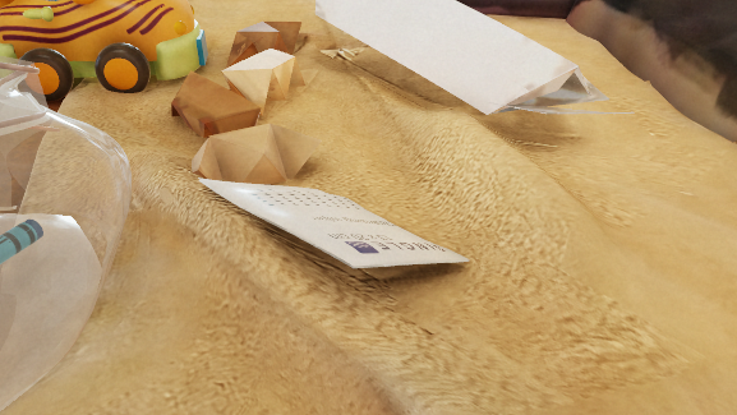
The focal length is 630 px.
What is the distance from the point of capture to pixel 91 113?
33.3cm

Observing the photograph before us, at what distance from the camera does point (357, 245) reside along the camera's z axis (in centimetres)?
19.4

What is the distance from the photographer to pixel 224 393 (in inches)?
6.79

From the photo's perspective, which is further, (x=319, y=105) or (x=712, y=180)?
(x=319, y=105)

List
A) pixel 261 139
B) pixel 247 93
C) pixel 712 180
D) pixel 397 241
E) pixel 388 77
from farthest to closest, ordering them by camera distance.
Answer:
pixel 388 77
pixel 247 93
pixel 712 180
pixel 261 139
pixel 397 241

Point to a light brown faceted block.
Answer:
(250,152)

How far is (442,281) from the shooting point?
0.719 feet

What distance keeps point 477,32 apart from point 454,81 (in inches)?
1.01

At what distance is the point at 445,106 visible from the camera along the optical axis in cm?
36.5

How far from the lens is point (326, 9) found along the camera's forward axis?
37.6 centimetres

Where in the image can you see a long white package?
(397,8)

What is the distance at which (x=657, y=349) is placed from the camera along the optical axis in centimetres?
18.6

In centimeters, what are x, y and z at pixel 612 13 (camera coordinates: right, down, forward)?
(18.2, -14.5, 47.0)

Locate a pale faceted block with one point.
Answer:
(277, 68)

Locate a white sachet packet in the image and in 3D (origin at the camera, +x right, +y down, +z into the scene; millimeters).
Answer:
[332,229], at (-12, 7, 207)

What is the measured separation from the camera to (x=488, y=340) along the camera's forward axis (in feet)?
0.624

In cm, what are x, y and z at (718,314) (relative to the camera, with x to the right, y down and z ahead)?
(11.3, 3.5, 20.4)

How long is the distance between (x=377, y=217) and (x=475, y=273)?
0.164 feet

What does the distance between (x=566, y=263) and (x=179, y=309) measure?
127 millimetres

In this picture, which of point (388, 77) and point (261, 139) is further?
point (388, 77)

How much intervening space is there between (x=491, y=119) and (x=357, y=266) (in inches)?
7.66
